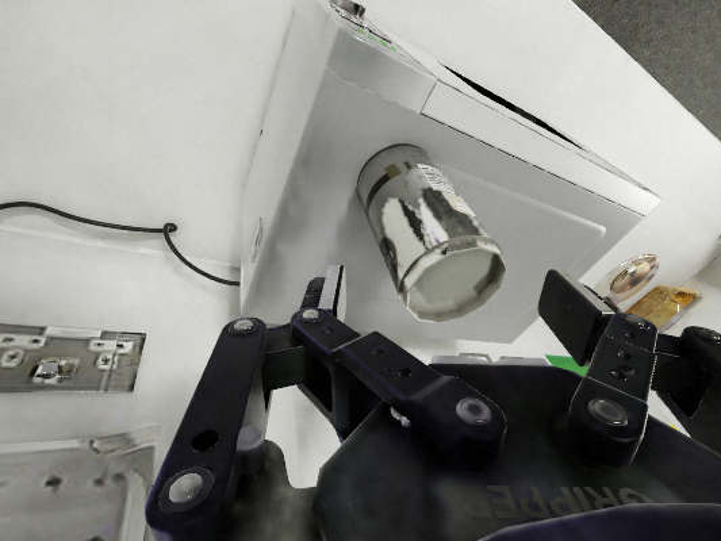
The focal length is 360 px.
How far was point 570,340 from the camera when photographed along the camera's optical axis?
5.10 inches

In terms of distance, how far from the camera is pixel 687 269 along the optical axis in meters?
1.09

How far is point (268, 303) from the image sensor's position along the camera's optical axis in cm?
38.6

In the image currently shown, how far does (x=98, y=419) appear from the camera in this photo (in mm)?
388

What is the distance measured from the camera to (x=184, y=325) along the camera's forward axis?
0.52 meters

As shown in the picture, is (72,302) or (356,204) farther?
(72,302)

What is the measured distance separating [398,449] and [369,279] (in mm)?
327

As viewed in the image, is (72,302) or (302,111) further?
(72,302)

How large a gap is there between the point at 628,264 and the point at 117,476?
118.2 centimetres

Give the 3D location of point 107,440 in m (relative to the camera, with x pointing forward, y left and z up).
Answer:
(0.374, 0.252, -0.171)

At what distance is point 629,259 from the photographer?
37.85 inches

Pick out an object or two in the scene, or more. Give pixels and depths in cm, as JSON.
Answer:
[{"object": "cylindrical container", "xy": [418, 223], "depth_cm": 22.3}, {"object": "golden-brown block", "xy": [662, 296], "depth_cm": 107.1}, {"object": "double wall socket", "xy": [25, 367], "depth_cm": 39.6}]

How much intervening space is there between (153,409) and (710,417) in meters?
0.48

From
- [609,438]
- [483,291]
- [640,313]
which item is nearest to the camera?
[609,438]

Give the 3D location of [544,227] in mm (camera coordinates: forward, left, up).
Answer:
(402, -212, 49)

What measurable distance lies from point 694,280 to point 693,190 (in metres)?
0.47

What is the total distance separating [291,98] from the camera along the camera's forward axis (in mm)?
344

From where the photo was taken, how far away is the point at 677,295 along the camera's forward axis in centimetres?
114.9
